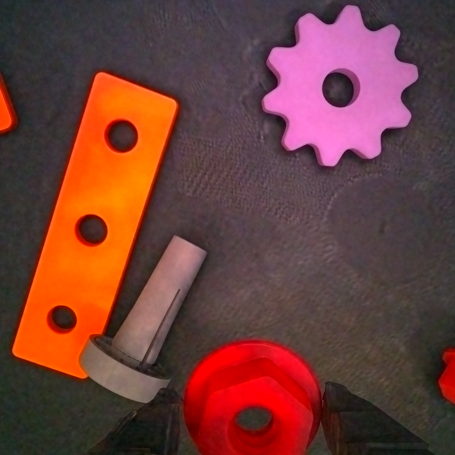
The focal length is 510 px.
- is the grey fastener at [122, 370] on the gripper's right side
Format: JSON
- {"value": false}
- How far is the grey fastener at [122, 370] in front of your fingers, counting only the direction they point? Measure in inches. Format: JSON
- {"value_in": 1.2}
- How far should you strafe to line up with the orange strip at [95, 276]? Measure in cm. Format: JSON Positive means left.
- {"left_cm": 5.5}
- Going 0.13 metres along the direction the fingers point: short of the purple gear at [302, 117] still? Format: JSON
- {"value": false}
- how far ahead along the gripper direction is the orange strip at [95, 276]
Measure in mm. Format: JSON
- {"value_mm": 64}
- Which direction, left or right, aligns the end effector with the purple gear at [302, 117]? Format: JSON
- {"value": "right"}
